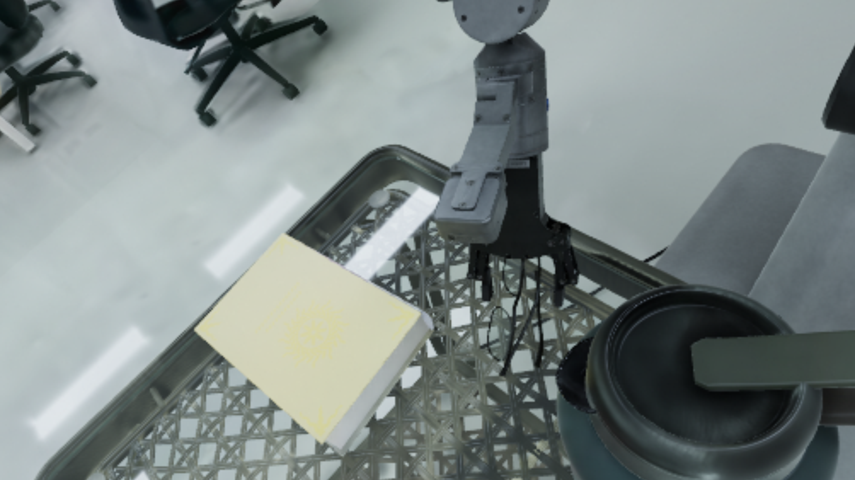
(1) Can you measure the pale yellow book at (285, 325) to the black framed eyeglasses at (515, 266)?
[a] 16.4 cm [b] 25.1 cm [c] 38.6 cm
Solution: b
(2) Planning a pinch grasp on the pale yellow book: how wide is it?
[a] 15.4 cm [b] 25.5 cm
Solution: a
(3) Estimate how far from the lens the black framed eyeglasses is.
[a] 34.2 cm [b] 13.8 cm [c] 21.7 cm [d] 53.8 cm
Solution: d
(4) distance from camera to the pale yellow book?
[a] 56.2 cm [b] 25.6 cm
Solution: a
